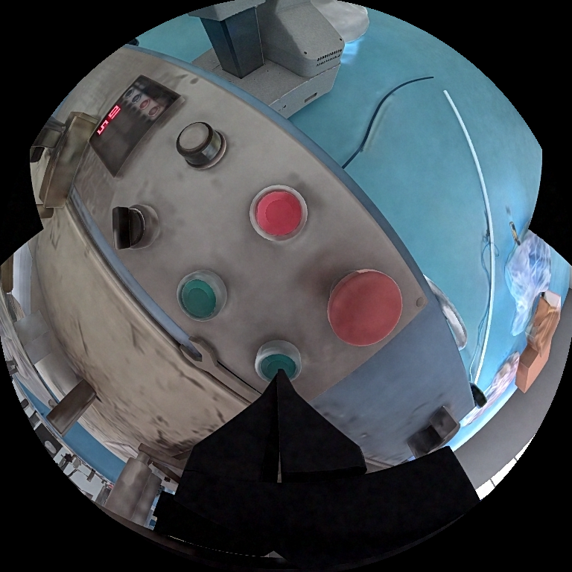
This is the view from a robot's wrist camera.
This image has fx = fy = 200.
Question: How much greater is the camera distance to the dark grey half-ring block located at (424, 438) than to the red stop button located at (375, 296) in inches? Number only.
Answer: 3

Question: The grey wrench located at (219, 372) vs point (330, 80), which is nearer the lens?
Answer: grey wrench located at (219, 372)

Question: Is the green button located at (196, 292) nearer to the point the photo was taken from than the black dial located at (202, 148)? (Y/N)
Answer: N

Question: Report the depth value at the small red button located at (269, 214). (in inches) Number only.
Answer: 4

